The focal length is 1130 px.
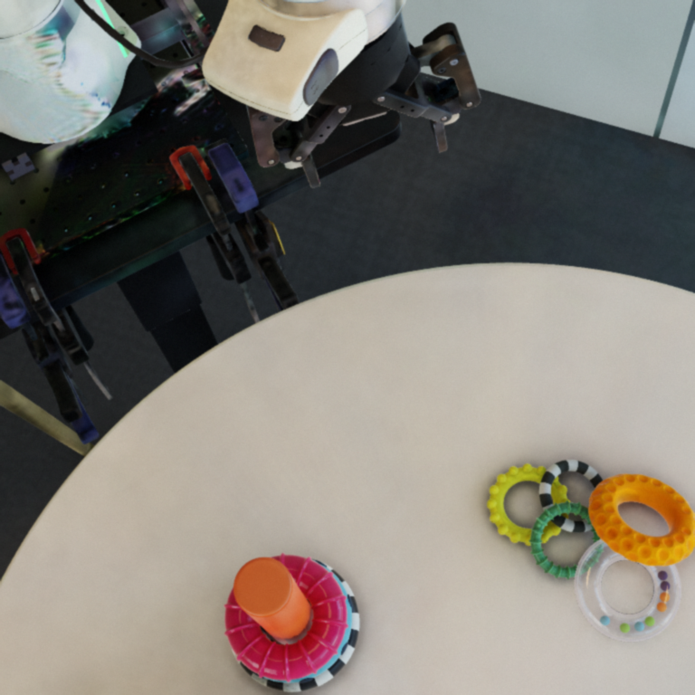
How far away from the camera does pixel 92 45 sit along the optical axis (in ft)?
3.455

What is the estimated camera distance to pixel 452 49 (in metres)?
0.702

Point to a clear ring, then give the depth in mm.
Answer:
(587, 604), 879 mm

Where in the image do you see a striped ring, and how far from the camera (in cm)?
[560,467], 92.6 cm

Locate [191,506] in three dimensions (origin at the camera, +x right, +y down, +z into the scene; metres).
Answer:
(-0.133, 0.136, 0.964)

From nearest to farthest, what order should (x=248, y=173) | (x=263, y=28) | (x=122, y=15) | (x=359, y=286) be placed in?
(x=263, y=28)
(x=359, y=286)
(x=248, y=173)
(x=122, y=15)

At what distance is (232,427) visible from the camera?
3.239ft

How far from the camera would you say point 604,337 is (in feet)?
3.247

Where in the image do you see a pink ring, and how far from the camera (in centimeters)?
[299,661], 83.2 centimeters

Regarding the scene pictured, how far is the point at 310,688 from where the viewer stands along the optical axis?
0.884 meters

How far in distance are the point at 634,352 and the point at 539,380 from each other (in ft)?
0.284

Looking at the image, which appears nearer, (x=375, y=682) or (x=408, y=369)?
(x=375, y=682)

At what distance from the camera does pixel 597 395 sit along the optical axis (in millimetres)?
970

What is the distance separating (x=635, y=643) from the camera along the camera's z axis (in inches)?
35.10

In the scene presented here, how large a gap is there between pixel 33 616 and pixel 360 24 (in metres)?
0.583

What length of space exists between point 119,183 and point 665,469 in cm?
57.4

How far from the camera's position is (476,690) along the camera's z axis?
888 millimetres

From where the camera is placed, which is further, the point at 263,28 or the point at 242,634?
the point at 242,634

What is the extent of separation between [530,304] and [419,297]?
0.099m

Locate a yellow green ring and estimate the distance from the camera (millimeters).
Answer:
(505, 480), 938 millimeters

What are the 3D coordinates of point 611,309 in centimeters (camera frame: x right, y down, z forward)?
(23.3, -3.4, 99.9)

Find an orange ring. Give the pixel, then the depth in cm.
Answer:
[658,493], 91.0 cm
